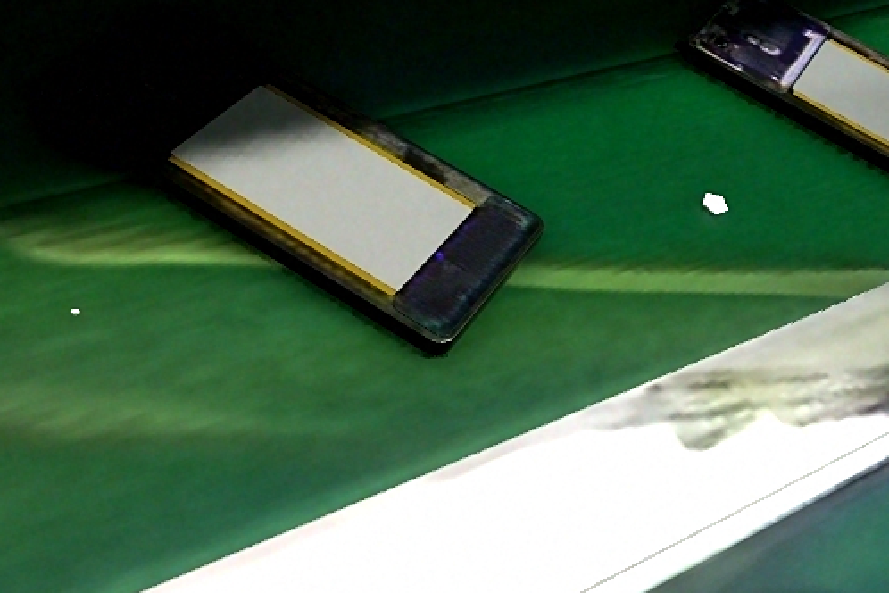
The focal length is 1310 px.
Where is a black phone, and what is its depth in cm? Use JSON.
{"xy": [407, 263], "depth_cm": 42.0}
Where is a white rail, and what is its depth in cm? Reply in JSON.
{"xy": [454, 543], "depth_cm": 33.8}
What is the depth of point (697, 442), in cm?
38.5
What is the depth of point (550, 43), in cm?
54.8
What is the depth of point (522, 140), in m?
0.497
